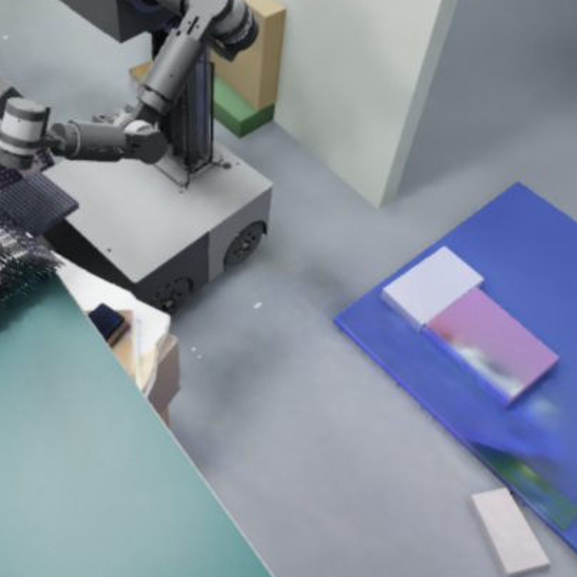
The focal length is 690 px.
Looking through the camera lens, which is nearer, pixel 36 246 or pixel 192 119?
pixel 36 246

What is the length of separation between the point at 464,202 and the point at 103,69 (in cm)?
162.9

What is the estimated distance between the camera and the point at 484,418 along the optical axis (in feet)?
6.914

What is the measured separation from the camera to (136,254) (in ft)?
6.475

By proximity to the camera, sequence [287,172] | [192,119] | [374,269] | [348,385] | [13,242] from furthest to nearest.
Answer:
[287,172], [374,269], [348,385], [192,119], [13,242]

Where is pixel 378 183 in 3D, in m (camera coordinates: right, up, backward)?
(0.325, 0.381, -2.513)

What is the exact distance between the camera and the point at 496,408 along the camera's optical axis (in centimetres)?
213.0

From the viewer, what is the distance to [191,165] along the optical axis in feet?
6.813

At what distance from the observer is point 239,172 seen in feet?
7.220

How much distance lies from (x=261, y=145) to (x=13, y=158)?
69.62 inches

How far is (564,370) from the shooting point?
223.1 cm

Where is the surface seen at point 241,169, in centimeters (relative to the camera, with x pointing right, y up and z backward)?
(-15.3, 38.6, -220.8)

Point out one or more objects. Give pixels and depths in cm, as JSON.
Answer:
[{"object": "white box", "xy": [516, 531], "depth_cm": 193.0}, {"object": "pink box", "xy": [487, 347], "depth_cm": 218.3}, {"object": "dark rectangular board", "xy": [20, 232], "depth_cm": 135.3}]

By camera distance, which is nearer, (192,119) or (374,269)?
(192,119)

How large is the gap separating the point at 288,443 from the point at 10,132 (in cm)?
130.1

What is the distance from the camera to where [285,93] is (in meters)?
2.666

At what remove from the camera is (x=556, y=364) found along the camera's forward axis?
2240mm

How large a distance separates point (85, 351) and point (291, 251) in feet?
4.098
